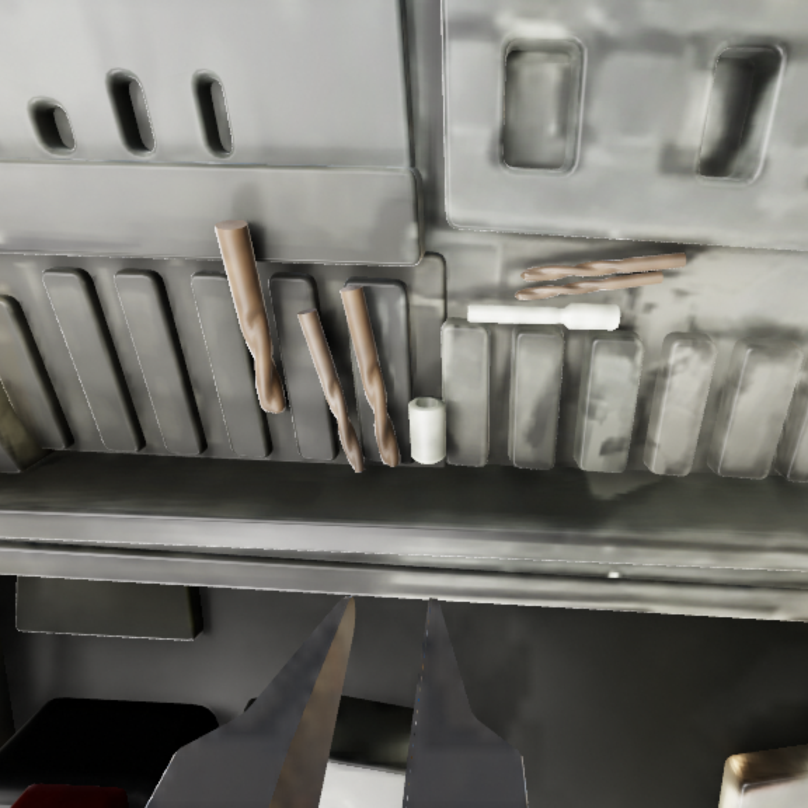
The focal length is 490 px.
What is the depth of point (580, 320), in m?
0.12
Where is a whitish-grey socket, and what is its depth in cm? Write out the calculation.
Position in the image: (425, 429)
Opposite edges: (426, 395), (430, 463)
Apparent size = √((430 - 426)² + (463 - 395)²) = 68 px
Actual size ≈ 1.9 cm
Depth = focal length × actual size / apparent size = 490 × 1.9 / 68 = 13.7 cm
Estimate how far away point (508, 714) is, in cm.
17.4
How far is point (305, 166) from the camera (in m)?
0.10
